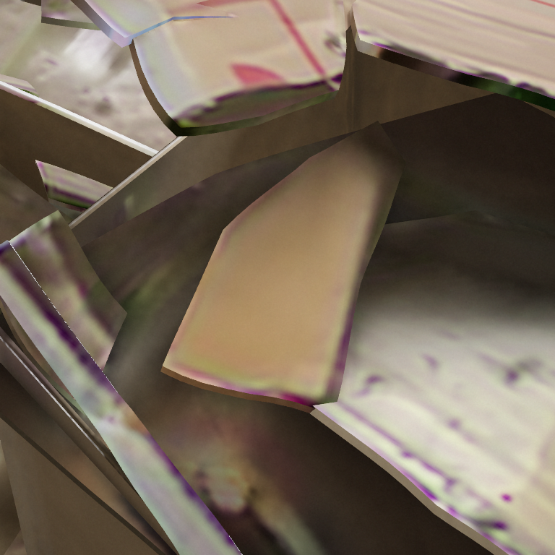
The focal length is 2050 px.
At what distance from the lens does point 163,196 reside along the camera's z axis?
64.4 cm

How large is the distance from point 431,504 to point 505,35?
15.3 centimetres

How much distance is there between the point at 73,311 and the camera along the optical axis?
1.845 ft

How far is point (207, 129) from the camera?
1.776 feet

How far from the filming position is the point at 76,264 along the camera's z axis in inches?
22.23

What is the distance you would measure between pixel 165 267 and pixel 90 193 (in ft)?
1.357

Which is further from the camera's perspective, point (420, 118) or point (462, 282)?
point (420, 118)

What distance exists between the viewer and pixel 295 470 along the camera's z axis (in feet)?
1.804

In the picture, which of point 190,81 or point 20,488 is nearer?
point 190,81

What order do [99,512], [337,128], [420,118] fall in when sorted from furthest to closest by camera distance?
[337,128] → [420,118] → [99,512]

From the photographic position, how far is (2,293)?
54.3 centimetres

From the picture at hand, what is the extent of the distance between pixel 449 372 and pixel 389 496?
0.037 metres

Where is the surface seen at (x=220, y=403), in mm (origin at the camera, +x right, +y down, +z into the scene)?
(-16, 34, 559)

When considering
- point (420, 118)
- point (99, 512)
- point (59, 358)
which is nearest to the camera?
point (59, 358)

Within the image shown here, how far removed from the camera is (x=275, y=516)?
0.543 m

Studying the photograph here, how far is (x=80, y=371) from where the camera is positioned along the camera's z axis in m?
0.539

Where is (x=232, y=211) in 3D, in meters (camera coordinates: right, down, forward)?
(-0.013, -0.019, 0.587)

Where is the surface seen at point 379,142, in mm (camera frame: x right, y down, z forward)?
(29, -38, 577)

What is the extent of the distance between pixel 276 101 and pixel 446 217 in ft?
0.236

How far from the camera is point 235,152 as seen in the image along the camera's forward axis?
683 millimetres

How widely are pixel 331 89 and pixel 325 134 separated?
7.77 inches

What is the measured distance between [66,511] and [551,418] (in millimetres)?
152

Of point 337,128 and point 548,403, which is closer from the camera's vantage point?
point 548,403
